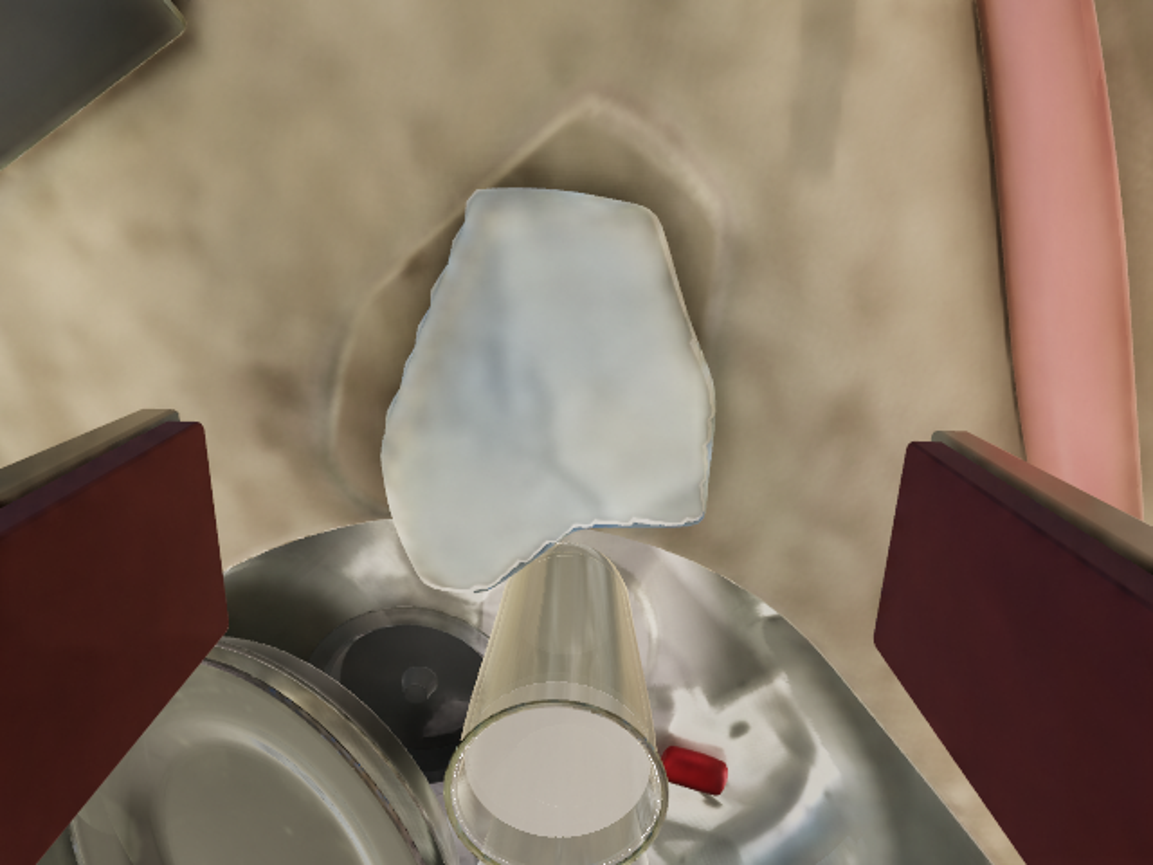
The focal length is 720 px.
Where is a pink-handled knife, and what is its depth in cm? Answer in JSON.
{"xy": [1063, 217], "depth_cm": 10.2}
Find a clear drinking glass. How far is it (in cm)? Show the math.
Pixel: (579, 736)
Edge pixels: (470, 703), (650, 703)
Size in the image = 650 − 470 = 180 px
True size ≈ 5.8 cm
Distance = focal length × true size / size in the image = 720 × 5.8 / 180 = 23.2 cm
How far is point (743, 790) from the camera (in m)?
0.367
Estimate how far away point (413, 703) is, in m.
0.364
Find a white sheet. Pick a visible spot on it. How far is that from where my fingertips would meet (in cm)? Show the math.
Where the fingertips would meet: pixel (555, 536), depth ≈ 7.4 cm
White sheet: pixel (573, 381), depth ≈ 11.4 cm
Forward = object depth − fingertip depth = 11.4 − 7.4 = 4.0 cm
Right of the fingertips ≈ 0.2 cm
Down from the fingertips ≈ -1.9 cm
Straight-line distance = √(forward² + right² + down²) = √(4.0² + 0.2² + (-1.9)²) = 4.4 cm
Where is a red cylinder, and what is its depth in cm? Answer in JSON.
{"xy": [687, 775], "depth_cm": 35.3}
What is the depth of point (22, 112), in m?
0.103
